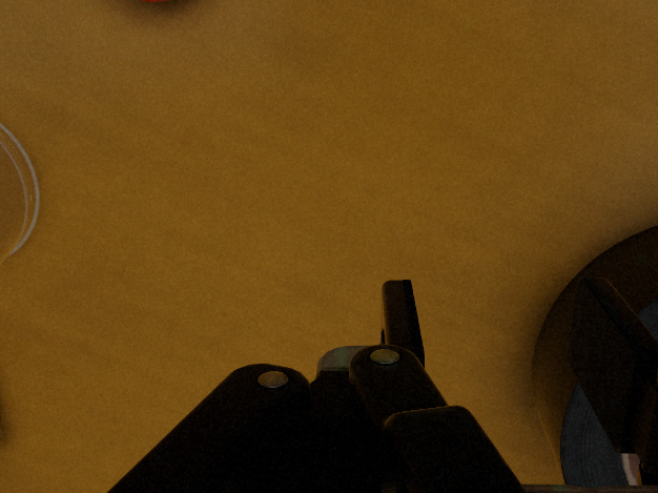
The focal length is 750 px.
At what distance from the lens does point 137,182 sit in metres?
0.27

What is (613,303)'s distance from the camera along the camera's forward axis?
0.15 metres

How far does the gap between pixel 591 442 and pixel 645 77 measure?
0.12m

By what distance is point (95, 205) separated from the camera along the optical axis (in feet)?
0.89

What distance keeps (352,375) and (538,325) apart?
0.567ft

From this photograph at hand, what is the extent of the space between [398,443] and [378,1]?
18.0 cm

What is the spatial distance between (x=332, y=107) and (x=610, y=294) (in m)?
0.13

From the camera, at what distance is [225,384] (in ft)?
0.38

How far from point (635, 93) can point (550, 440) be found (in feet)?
0.40

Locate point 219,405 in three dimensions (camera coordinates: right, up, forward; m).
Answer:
(-0.016, -0.024, 0.111)

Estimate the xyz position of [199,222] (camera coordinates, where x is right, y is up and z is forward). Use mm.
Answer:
(-47, 9, 271)

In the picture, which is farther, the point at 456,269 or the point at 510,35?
the point at 456,269

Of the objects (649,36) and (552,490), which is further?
(649,36)

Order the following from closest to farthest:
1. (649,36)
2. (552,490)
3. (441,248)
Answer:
(552,490) < (649,36) < (441,248)

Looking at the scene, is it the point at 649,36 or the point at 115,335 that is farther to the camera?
the point at 115,335

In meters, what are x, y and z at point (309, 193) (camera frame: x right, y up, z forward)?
(-0.007, 0.018, 0.265)

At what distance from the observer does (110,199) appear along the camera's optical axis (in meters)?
0.27

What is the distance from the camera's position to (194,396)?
0.966 feet

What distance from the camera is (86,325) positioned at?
287mm

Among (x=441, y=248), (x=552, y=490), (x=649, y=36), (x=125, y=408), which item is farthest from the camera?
(x=125, y=408)

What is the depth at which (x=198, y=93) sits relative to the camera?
25.6 cm

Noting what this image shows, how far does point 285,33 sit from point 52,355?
15.2cm

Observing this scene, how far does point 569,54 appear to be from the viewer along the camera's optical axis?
0.805 feet
